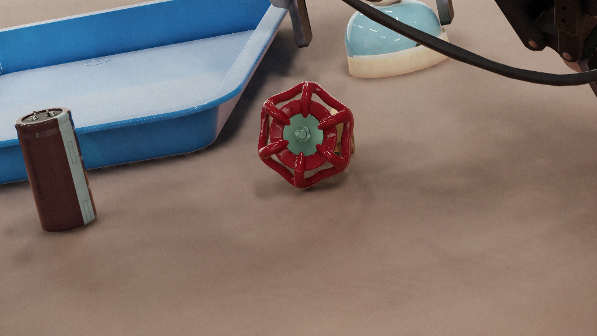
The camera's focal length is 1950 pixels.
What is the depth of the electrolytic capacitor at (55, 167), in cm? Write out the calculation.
True span ≈ 6.6 cm
Opposite edges: (40, 109), (71, 229)
Span in the image = √((71 - 40)² + (229 - 109)²) = 124 px
Distance = focal length × true span / span in the image = 1950 × 6.6 / 124 = 103.8 cm
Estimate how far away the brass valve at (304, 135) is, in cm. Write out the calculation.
True span ≈ 5.3 cm
Opposite edges: (259, 157), (352, 113)
Span in the image = √((352 - 259)² + (157 - 113)²) = 103 px
Distance = focal length × true span / span in the image = 1950 × 5.3 / 103 = 100.3 cm
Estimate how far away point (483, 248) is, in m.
0.865
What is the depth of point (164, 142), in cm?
111.4
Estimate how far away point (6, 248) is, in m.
1.019
